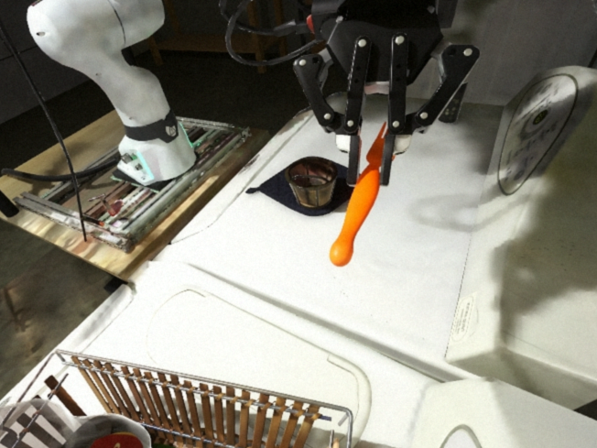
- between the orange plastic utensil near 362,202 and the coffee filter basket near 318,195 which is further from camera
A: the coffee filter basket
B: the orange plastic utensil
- A: the coffee filter basket
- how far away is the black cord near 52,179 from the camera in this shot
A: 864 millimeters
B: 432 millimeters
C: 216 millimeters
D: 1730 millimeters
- A: 864 millimeters
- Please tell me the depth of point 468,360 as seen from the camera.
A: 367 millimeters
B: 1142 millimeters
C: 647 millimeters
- A: 367 millimeters
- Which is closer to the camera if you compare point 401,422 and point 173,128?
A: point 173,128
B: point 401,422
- B: point 401,422
